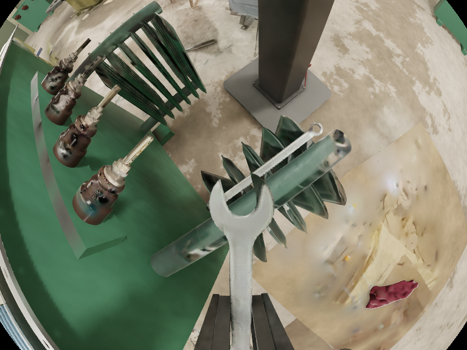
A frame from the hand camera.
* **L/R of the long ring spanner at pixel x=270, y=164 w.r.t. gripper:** Right.
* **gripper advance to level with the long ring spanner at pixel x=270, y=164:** 163 mm.
